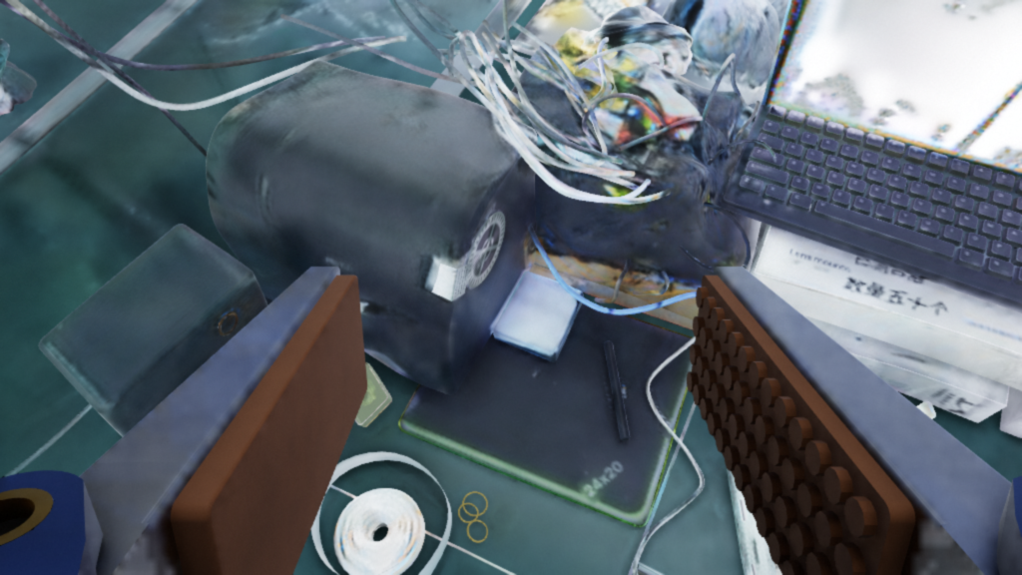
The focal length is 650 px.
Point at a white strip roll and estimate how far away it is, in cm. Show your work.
Position in the image: (409, 530)
Endpoints: (334, 531), (424, 531)
Span in the image = 424 - 334 = 90 px
Physical span ≈ 7.5 cm
Distance from the camera = focal length * physical span / span in the image = 650 * 7.5 / 90 = 54.2 cm
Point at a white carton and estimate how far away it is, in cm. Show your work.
Position in the image: (895, 297)
Endpoints: (882, 340), (905, 273)
Span in the image = sqrt((905 - 882)^2 + (340 - 273)^2) = 71 px
Physical span ≈ 6.3 cm
Distance from the camera = focal length * physical span / span in the image = 650 * 6.3 / 71 = 57.7 cm
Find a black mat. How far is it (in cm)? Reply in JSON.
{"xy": [558, 414], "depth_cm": 61.4}
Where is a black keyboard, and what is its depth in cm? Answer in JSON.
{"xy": [895, 185], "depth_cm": 60.4}
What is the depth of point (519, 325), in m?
0.65
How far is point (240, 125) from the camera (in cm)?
55.4
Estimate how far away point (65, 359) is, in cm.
44.3
